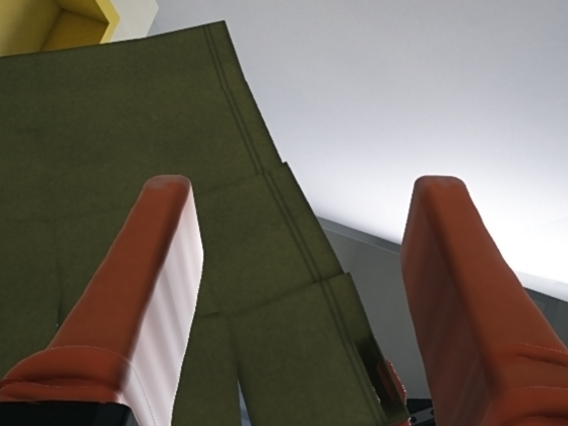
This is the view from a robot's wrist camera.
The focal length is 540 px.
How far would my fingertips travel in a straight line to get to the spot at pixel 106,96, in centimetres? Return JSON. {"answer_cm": 33.7}
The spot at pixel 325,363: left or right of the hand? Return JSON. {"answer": "right"}
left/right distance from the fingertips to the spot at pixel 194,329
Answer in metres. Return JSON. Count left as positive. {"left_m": 0.056}
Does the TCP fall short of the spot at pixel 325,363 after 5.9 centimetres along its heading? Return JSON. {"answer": true}
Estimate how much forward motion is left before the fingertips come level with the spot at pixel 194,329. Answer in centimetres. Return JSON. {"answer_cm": 9.1}
